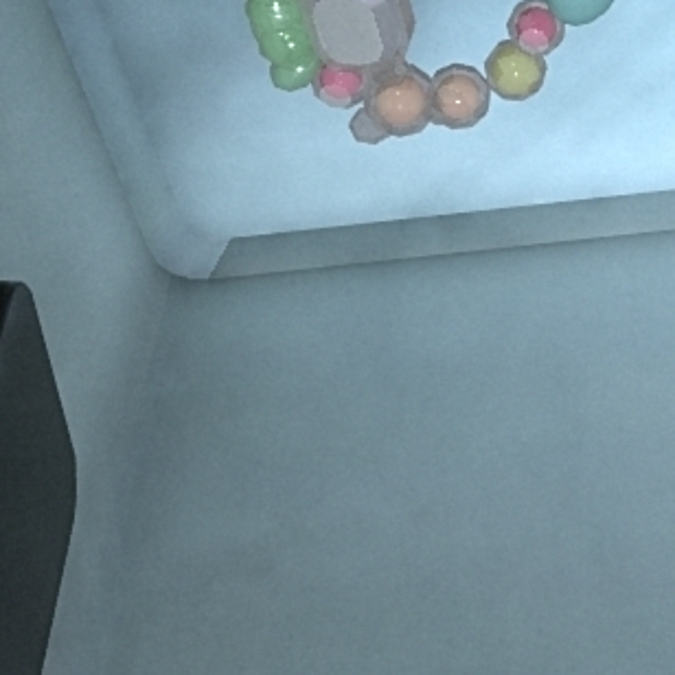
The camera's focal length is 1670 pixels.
From where this photo was taken, how far away is the colourful charm bracelet at (362, 44)?
Options: 24.6 cm | 13.0 cm | 46.5 cm | 6.9 cm
Answer: 24.6 cm
distance from camera to the spot at (224, 406)?
Options: 27.4 cm | 47.8 cm
Answer: 27.4 cm
In terms of distance from the camera, does the spot at (198, 211) exceed the spot at (18, 288)?
Options: Yes | No
Answer: Yes
What distance is the spot at (53, 9) from the camera at?
Options: 25.5 cm | 12.8 cm
Answer: 25.5 cm
What is the distance between the camera and the spot at (595, 608)?
Options: 23.4 cm | 36.0 cm
Answer: 23.4 cm
The spot at (467, 364) — depth?
Options: 18.4 cm | 57.2 cm | 39.2 cm | 26.8 cm
Answer: 26.8 cm
Let me know the depth of the spot at (314, 235).
Options: 29.0 cm | 62.8 cm
Answer: 29.0 cm
